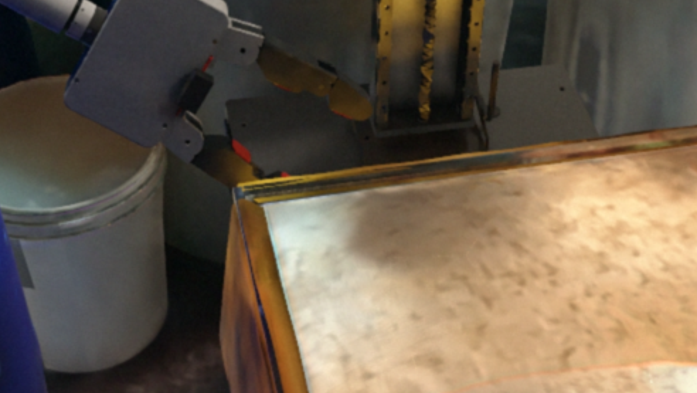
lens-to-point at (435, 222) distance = 1.43 m.
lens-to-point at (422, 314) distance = 1.33 m.
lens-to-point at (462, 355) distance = 1.29 m.
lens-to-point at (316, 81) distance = 1.49 m.
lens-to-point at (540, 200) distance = 1.46 m.
